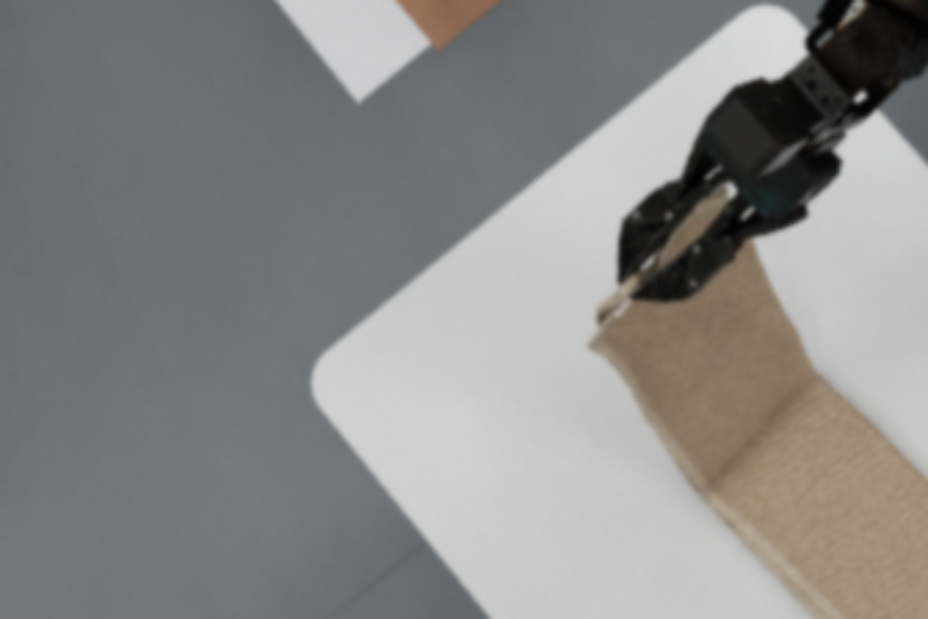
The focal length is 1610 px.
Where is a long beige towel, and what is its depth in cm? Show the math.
Location: (758, 385)
Edges: (770, 573), (908, 459)
Size in pixels = √((908 − 770)² + (573 − 459)²) = 179 px
Physical size ≈ 16.6 cm
Distance = focal length × physical size ÷ size in pixels = 1610 × 16.6 ÷ 179 = 149.3 cm
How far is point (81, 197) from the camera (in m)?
2.388
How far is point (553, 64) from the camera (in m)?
2.391
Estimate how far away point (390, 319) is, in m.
1.543
